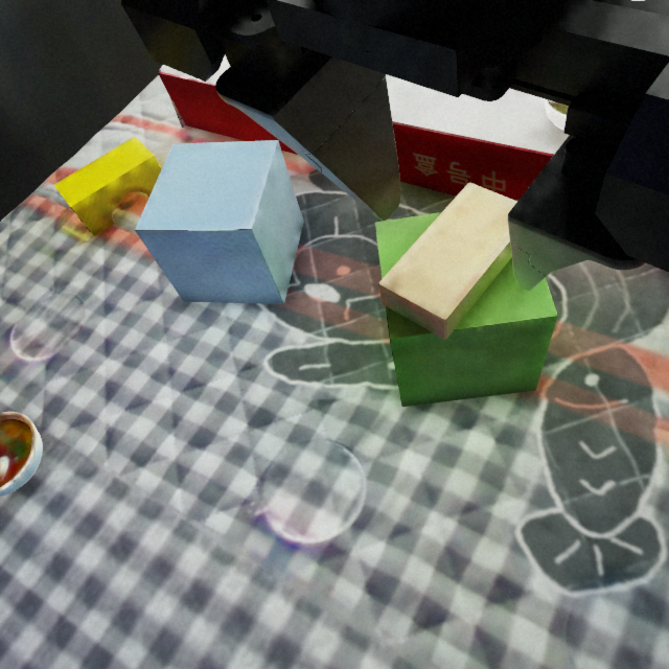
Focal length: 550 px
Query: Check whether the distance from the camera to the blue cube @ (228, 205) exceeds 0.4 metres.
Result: No.
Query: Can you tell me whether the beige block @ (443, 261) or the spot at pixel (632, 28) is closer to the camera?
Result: spot at pixel (632, 28)
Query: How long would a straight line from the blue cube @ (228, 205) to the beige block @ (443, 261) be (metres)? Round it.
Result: 0.11
